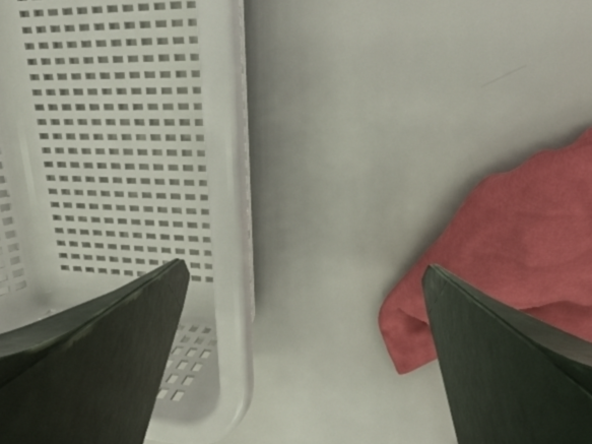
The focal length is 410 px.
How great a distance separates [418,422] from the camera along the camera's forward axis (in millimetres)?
322

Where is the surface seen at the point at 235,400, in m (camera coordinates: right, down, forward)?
(-0.034, 0.100, 0.227)

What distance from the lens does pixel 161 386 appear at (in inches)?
10.65

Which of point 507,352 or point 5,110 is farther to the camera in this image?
point 5,110

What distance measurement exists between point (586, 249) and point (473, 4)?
0.532 ft

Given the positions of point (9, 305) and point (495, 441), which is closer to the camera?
point (495, 441)

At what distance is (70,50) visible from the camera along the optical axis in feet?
1.063

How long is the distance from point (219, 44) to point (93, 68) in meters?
0.184

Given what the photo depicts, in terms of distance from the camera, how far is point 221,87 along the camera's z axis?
191mm

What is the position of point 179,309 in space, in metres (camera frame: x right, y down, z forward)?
(-0.040, 0.030, 0.142)

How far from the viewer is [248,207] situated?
0.973 ft

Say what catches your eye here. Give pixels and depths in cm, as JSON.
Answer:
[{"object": "white plastic basket", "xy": [222, 113], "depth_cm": 19.3}]

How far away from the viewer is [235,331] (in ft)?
0.713

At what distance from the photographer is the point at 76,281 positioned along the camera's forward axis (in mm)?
372

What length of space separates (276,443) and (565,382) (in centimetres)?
34.7

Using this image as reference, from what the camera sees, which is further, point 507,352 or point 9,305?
point 9,305

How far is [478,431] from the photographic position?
0.101 m

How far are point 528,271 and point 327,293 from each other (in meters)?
0.148
